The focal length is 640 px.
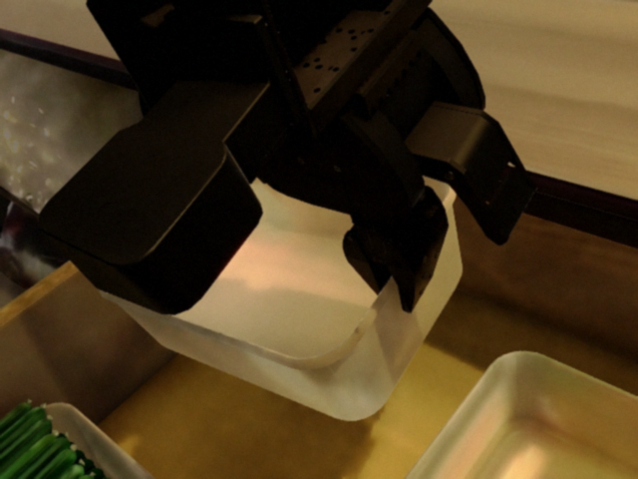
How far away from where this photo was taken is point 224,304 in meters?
0.485

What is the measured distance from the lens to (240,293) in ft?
1.602

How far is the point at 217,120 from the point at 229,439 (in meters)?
0.388

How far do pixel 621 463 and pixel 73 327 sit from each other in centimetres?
41.4

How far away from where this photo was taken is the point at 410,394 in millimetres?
520

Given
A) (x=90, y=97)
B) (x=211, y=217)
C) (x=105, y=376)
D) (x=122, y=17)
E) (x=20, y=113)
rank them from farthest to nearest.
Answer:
(x=20, y=113)
(x=90, y=97)
(x=105, y=376)
(x=122, y=17)
(x=211, y=217)

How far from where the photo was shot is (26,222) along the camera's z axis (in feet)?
5.255

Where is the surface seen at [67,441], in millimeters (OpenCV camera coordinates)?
(-177, 142, 451)

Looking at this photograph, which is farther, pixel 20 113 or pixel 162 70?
pixel 20 113

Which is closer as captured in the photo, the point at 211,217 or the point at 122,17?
the point at 211,217

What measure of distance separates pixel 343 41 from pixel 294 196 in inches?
2.74

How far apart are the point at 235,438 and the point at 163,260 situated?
15.18 inches

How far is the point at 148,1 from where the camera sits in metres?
0.234

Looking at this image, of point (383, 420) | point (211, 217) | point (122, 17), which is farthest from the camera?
point (383, 420)

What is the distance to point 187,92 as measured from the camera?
20.2cm

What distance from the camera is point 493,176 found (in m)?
0.253

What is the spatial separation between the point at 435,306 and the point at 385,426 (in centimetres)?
15.8

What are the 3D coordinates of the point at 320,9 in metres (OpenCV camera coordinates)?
(0.001, -0.092, 0.255)

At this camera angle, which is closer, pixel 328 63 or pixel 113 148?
pixel 113 148

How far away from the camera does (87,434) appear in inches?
19.04

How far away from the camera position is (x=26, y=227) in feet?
5.242

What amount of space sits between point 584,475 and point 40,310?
408 millimetres

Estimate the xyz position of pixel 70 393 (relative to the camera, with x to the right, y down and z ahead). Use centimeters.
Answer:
(-20.3, 12.6, 52.3)
